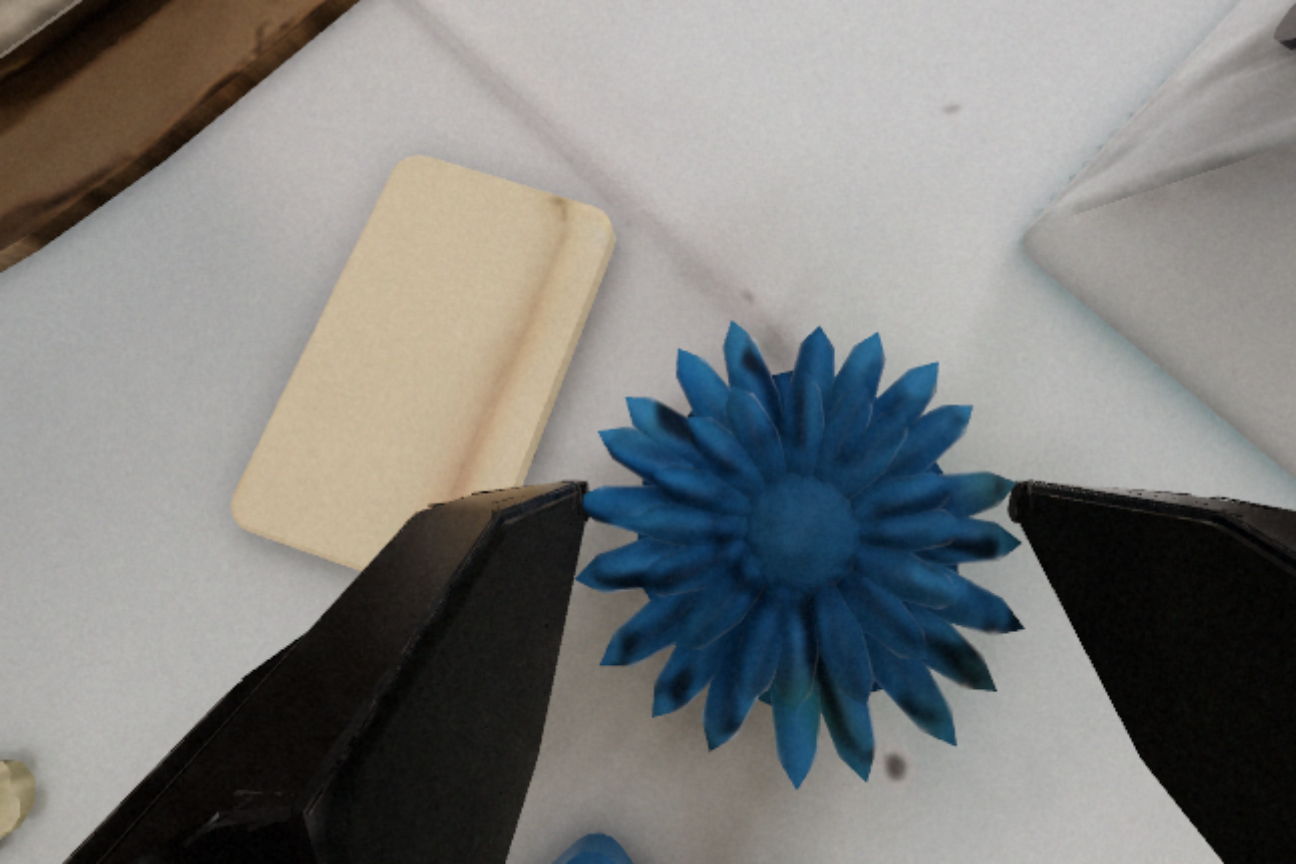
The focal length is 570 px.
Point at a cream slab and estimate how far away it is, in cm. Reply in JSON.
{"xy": [462, 265], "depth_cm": 12.9}
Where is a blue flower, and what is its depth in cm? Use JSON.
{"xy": [841, 532], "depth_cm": 7.1}
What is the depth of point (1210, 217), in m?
0.098
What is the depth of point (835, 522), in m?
0.071
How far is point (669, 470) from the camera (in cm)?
7.5
